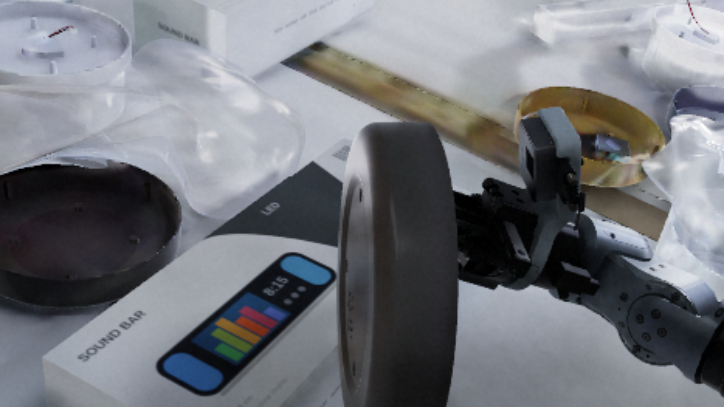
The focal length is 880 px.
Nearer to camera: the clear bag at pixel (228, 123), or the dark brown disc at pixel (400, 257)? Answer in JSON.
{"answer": "dark brown disc"}
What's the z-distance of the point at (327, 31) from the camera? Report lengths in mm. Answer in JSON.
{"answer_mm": 1167}
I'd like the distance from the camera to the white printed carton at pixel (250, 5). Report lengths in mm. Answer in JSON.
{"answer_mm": 1000}
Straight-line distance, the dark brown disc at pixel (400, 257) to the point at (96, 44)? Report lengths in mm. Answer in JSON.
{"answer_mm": 656}
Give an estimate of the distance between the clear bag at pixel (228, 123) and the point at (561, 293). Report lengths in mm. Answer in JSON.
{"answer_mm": 386}
